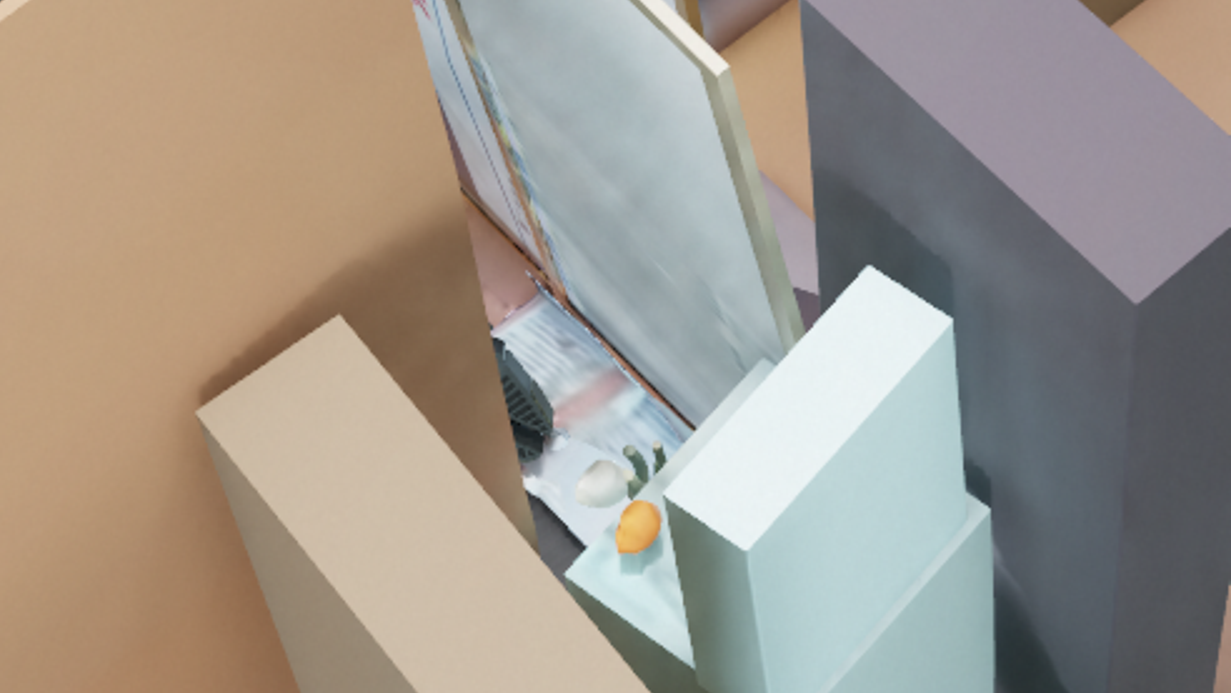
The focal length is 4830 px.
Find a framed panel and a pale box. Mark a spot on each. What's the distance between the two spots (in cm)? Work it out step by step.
Framed panel: at (689, 218), depth ≈ 220.8 cm
Pale box: at (781, 616), depth ≈ 208.2 cm
Offset across the image ≈ 18.3 cm
Depth offset = 220.8 − 208.2 = 12.6 cm
Distance = √(offset across the image² + depth offset²) = √(18.3² + 12.6²) = 22.2 cm
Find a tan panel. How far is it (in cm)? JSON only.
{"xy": [76, 511], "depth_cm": 189.8}
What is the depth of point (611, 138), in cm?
222.2
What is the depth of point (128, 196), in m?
1.799
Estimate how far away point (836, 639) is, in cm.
215.0
